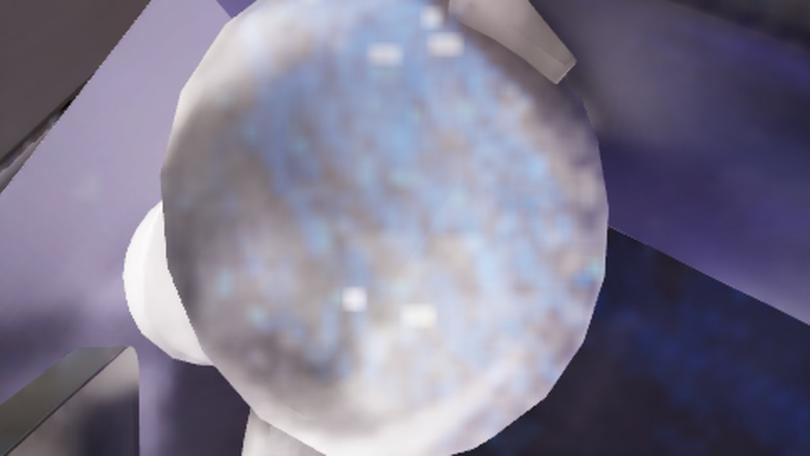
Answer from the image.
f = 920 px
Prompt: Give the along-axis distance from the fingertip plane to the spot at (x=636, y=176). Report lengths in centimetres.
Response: The along-axis distance from the fingertips to the spot at (x=636, y=176) works out to 2.2 centimetres.

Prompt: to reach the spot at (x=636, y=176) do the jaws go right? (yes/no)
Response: yes

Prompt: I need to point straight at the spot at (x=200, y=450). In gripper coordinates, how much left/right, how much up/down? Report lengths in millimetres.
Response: To center the spot at (x=200, y=450) on the tool axis, the gripper moves 48 millimetres to the left and 27 millimetres down.

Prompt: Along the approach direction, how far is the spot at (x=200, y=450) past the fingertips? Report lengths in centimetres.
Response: The forward offset of the spot at (x=200, y=450) from the gripper's fingertips along the gripper's pointing direction is 5.8 centimetres.

